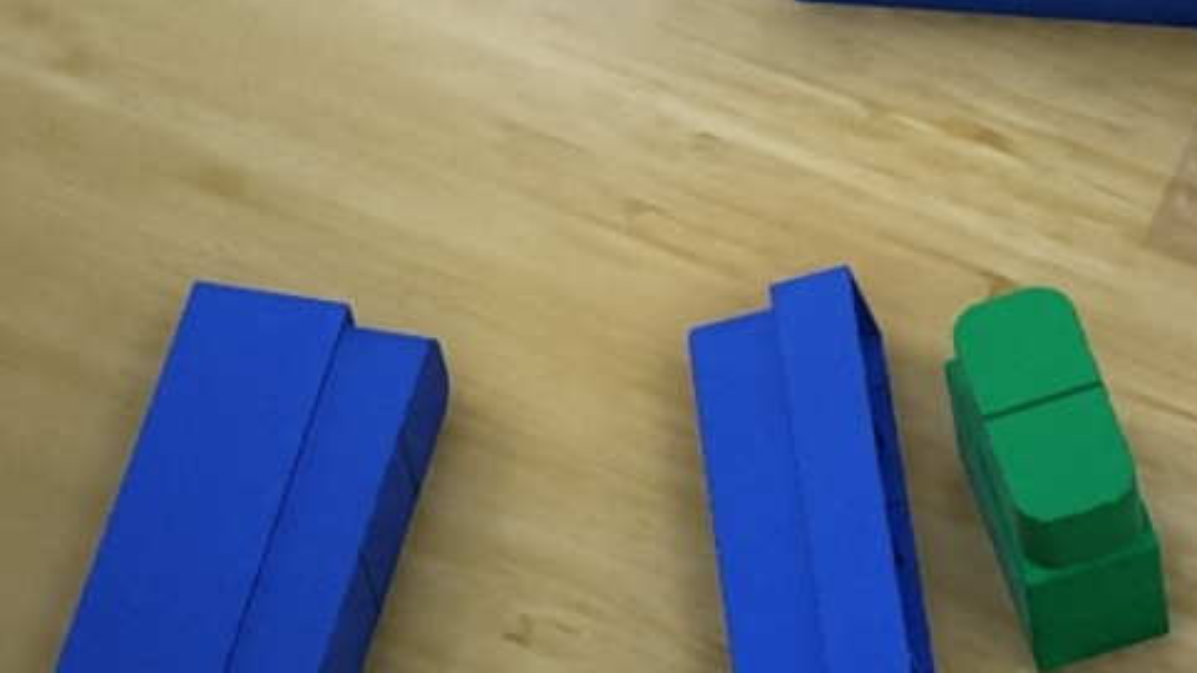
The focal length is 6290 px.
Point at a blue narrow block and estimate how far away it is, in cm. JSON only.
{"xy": [781, 378], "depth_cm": 142.2}
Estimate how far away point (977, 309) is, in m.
1.393
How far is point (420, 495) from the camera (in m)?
1.447
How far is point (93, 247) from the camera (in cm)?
149.7
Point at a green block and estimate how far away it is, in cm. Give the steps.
Position in the image: (1039, 532)
Endpoints: (988, 300), (1116, 650)
Size in the image = sqrt((1116 - 988)^2 + (650 - 300)^2) = 373 px
Real size ≈ 8.4 cm
Depth = focal length * real size / size in the image = 6290 * 8.4 / 373 = 141.7 cm
